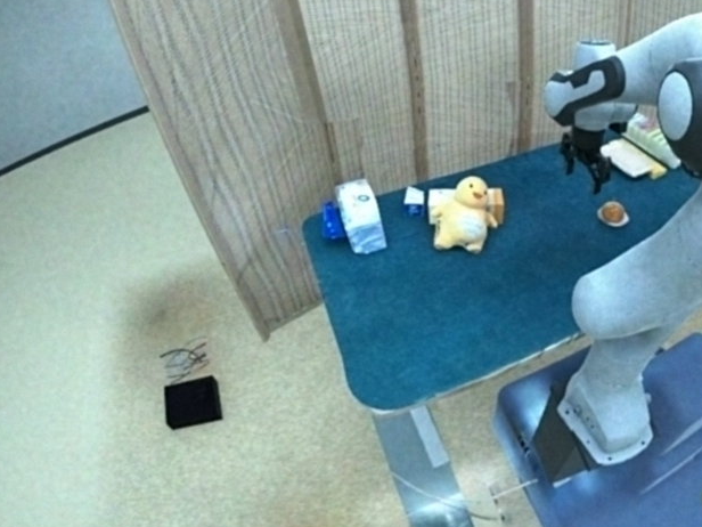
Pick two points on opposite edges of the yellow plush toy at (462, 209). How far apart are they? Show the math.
True size ≈ 17.7 cm
Endpoints: (459, 182), (467, 248)
Size in pixels = √((467 − 459)² + (248 − 182)²) = 66 px
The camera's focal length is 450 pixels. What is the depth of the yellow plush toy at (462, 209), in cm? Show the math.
Depth = focal length × true size / size in pixels = 450 × 17.7 / 66 = 120.7 cm
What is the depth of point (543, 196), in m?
1.308
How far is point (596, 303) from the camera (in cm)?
55.2
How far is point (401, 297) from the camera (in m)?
1.119
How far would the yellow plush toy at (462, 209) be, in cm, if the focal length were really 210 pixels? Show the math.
Depth = focal length × true size / size in pixels = 210 × 17.7 / 66 = 56.3 cm
